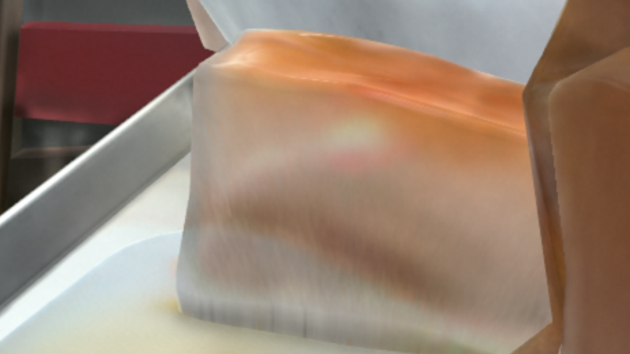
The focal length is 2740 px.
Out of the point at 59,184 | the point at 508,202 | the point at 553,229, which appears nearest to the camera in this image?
the point at 553,229

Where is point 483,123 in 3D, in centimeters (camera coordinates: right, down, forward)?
(3.5, -1.1, 56.6)

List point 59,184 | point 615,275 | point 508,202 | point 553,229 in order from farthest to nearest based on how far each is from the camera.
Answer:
point 59,184 > point 508,202 > point 553,229 > point 615,275

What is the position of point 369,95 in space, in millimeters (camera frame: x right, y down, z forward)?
(11, -17, 571)

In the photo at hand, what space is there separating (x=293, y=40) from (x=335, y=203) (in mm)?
48

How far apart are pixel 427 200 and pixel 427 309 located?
2.4cm

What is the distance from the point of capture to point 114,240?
727mm

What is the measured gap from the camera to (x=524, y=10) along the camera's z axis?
73.4cm

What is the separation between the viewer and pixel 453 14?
2.425 feet

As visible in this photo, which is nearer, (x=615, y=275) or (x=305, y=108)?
(x=615, y=275)

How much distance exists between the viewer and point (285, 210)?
0.58 metres

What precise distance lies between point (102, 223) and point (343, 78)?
0.568 ft

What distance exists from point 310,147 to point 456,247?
0.122 feet

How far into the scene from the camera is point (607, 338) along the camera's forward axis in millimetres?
303

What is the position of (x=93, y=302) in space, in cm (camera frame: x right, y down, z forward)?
(-4.9, 2.8, 60.2)

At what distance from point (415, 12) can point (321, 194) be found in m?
0.18

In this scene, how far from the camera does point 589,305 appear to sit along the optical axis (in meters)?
0.31

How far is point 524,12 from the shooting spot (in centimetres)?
73.5

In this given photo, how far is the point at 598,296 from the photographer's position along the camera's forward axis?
0.30m

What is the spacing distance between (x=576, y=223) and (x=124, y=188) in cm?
46.0

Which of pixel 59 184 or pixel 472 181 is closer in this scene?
pixel 472 181

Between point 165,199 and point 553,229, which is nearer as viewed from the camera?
point 553,229

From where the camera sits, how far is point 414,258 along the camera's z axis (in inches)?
22.58
